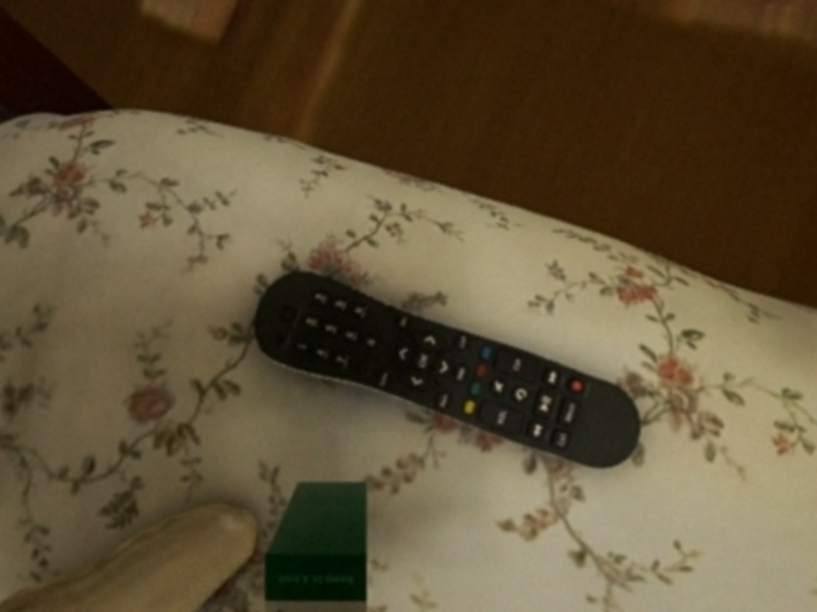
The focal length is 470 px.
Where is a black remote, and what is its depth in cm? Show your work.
Position in the image: (322, 332)
Edges: (257, 305), (640, 433)
Span in the image = sqrt((640 - 257)**2 + (433 - 305)**2) = 404 px
True span ~ 19.3 cm
Depth = focal length * true span / span in the image = 470 * 19.3 / 404 = 22.5 cm
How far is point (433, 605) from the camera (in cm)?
23.7
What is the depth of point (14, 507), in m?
0.256
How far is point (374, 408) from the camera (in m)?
0.250
